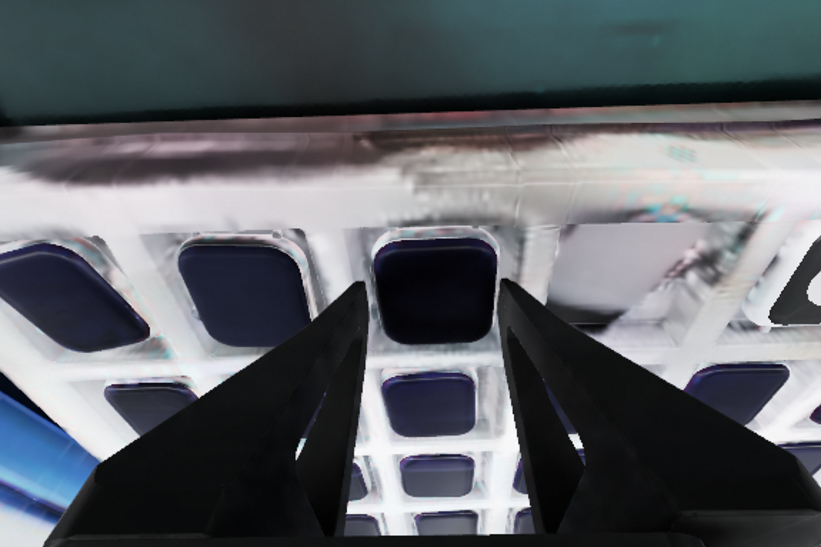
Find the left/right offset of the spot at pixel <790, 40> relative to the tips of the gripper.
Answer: right by 4.5 inches
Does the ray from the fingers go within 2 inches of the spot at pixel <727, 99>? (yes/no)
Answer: no
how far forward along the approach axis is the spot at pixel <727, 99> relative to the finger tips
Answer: 1.8 inches
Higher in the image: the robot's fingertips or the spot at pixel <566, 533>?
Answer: the robot's fingertips
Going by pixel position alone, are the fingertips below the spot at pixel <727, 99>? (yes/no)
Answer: yes
